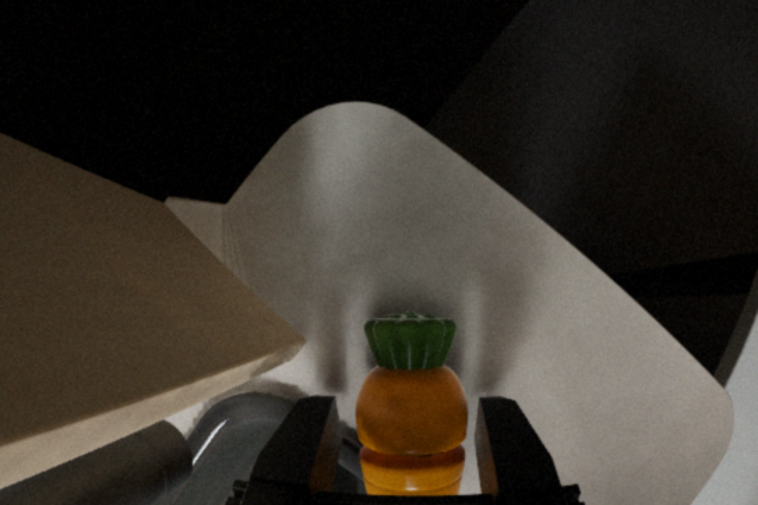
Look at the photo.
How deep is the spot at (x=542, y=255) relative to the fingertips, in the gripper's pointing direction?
0.039 m
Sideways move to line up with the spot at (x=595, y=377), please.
right 0.077 m
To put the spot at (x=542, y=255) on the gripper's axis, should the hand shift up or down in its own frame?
up
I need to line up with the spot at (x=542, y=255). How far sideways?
right 0.053 m
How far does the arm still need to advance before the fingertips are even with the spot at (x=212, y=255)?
0.035 m
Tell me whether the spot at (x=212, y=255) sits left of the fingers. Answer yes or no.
yes
